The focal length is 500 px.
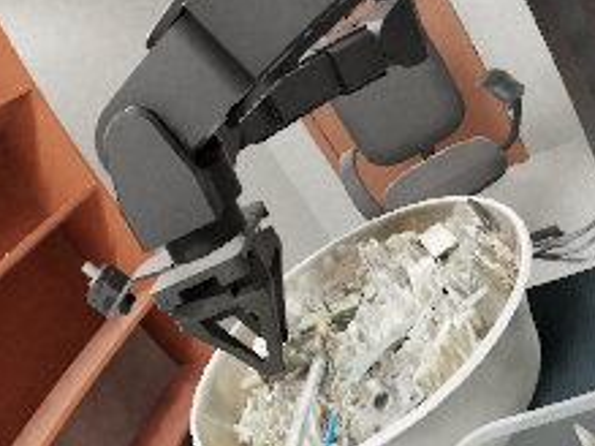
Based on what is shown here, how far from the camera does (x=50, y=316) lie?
1.61m

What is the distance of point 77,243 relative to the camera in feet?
5.79

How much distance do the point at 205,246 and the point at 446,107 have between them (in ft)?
5.27

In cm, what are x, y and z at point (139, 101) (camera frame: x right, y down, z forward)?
(-9.2, -6.9, 27.4)

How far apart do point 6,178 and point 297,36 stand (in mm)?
1790

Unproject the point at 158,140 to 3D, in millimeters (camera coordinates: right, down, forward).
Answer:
(-78, -46, 271)

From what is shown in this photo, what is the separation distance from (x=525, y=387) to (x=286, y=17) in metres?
0.25

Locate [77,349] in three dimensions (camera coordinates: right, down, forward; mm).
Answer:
(-809, 418, 1648)

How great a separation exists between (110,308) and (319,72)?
19.39 inches

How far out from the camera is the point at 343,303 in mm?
370

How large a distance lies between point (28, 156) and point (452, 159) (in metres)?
1.49

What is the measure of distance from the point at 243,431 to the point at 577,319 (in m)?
0.27

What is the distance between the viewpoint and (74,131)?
1.97 m

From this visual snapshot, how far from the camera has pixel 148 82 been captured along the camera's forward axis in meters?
0.27

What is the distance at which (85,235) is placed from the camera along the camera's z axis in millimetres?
1718

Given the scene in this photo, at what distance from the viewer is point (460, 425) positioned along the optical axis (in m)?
0.24

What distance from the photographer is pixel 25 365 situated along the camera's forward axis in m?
1.48

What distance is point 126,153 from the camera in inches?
10.82
